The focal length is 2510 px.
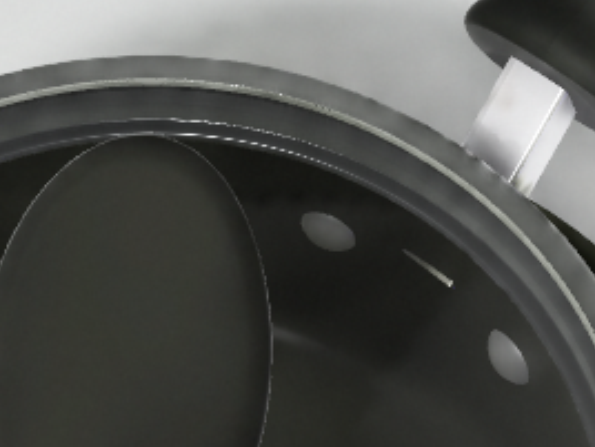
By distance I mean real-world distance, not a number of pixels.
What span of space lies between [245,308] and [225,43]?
0.177 m

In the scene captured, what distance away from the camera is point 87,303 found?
0.314m

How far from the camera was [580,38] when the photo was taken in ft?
1.254

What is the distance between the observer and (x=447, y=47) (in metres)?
0.484

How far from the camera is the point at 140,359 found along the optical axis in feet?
1.018

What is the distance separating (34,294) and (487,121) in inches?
4.21

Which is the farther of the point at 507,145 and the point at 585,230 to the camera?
the point at 585,230

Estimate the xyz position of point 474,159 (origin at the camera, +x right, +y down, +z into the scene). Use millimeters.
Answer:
(26, -10, 375)

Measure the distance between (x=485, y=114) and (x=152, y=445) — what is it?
0.113 m

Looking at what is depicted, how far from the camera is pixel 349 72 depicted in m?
0.482

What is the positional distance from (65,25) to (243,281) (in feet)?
0.597

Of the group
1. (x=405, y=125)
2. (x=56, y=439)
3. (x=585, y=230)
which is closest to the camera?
(x=56, y=439)

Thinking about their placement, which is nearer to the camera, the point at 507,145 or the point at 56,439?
the point at 56,439

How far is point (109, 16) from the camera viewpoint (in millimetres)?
489

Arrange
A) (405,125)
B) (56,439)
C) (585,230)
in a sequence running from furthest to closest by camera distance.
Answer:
(585,230) > (405,125) > (56,439)

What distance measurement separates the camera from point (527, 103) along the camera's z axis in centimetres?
39.4

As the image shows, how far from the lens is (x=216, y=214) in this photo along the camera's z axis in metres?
0.320

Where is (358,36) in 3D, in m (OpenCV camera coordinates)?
(0.012, -0.036, 0.486)

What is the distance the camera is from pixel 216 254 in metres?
0.318

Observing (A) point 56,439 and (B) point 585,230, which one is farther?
(B) point 585,230

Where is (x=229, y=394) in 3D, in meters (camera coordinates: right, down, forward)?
(-0.008, 0.021, 0.308)
